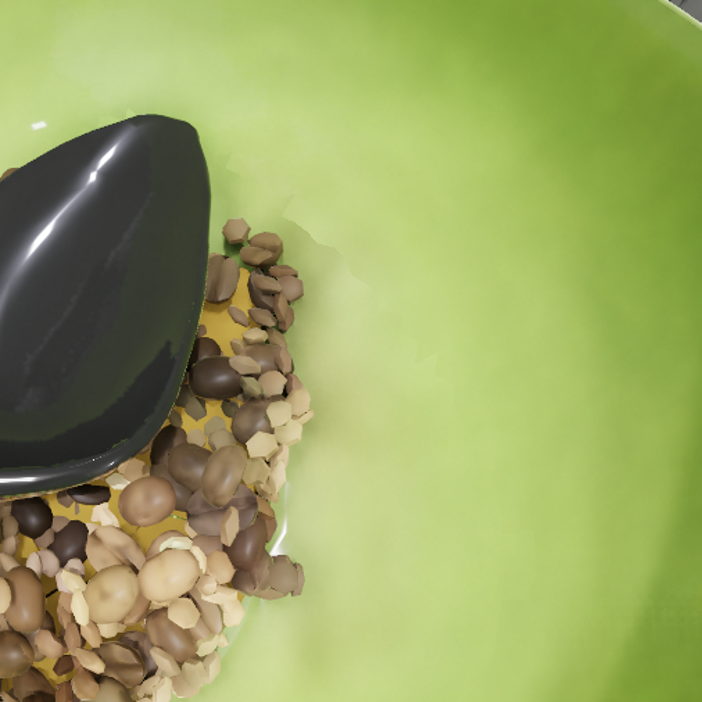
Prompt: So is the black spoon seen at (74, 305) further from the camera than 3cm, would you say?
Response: yep

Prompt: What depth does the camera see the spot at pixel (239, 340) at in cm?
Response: approx. 8.0cm

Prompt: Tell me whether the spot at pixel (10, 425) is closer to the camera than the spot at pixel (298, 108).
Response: yep

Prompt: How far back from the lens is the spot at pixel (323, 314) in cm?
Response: approx. 8.1cm

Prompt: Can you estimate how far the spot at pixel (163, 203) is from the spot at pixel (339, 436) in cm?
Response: approx. 5.3cm

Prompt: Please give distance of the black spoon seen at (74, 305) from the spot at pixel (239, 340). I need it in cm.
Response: approx. 3.1cm

